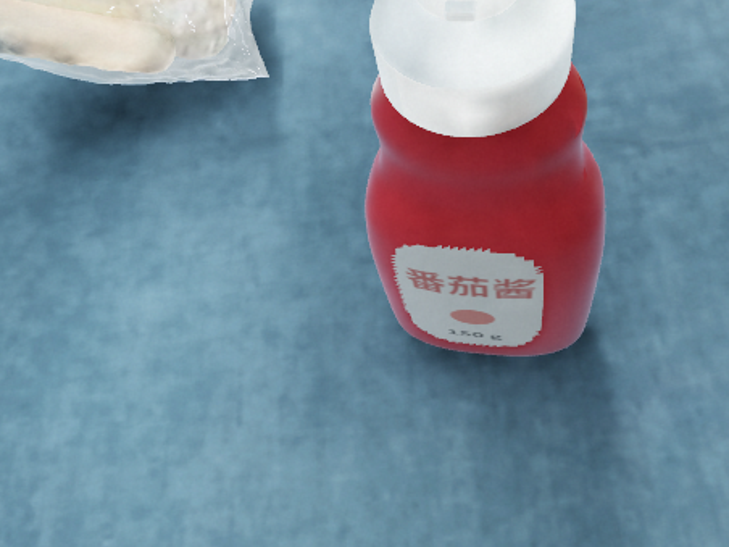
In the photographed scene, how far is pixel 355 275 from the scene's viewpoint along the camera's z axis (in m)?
0.296

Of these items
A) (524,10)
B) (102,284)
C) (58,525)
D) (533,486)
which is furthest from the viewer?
(102,284)

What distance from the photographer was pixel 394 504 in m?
0.252

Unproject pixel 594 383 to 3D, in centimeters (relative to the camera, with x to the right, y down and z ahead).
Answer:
(8.3, 4.0, 25.8)

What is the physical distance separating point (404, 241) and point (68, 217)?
0.659 ft

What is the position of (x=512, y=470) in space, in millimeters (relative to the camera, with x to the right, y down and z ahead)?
(51, 68, 250)

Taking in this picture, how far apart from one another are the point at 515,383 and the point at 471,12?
16.4 cm

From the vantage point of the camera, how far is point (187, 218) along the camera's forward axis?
324mm

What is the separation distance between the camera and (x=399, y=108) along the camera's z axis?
0.502 feet

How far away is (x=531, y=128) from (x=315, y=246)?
0.164 m

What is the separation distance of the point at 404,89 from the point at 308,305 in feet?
0.526

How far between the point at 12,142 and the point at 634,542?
0.328 meters

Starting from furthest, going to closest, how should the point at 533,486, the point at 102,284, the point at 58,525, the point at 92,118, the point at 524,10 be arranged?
the point at 92,118 > the point at 102,284 > the point at 58,525 > the point at 533,486 > the point at 524,10

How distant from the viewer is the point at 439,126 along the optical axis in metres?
0.148

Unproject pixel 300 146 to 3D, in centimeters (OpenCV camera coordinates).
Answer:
(-2.9, -5.8, 33.2)

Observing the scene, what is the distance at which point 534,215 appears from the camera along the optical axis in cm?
17.9

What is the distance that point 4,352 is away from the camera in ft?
1.015

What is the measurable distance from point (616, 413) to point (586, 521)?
0.128 feet

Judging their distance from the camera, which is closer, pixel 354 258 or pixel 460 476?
pixel 460 476

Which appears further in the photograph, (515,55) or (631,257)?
(631,257)

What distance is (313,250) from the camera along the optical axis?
1.001 feet

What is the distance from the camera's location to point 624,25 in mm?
331

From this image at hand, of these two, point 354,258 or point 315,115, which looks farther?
point 315,115
